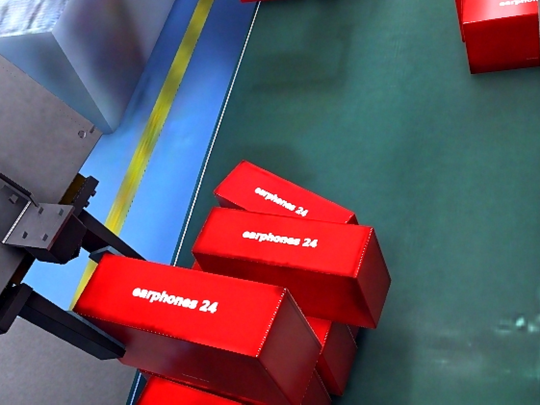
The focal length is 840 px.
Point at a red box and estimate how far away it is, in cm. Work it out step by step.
Pixel: (148, 319)
Edges: (82, 292), (318, 357)
Span in pixels = sqrt((318 - 82)**2 + (357 - 292)**2) = 245 px
True span ~ 13.7 cm
Depth = focal length * true span / span in pixels = 840 * 13.7 / 245 = 47.0 cm
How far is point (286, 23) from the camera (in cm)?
93.7
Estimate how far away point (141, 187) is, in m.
1.707
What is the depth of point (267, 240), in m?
0.565
